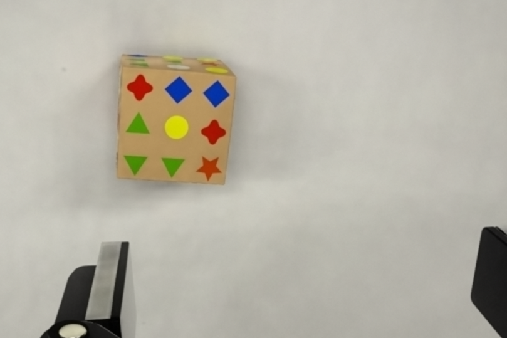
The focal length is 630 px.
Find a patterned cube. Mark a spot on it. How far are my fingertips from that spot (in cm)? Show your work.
Where the fingertips would meet: at (292, 250), depth ≈ 16.8 cm
Patterned cube: at (175, 95), depth ≈ 29.0 cm
Forward = object depth − fingertip depth = 29.0 − 16.8 = 12.2 cm
Right of the fingertips ≈ -3.3 cm
Down from the fingertips ≈ -6.9 cm
Straight-line distance = √(forward² + right² + down²) = √(12.2² + (-3.3)² + (-6.9)²) = 14.4 cm
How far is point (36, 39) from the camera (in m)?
0.33
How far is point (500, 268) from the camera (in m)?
0.14
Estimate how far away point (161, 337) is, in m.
0.40
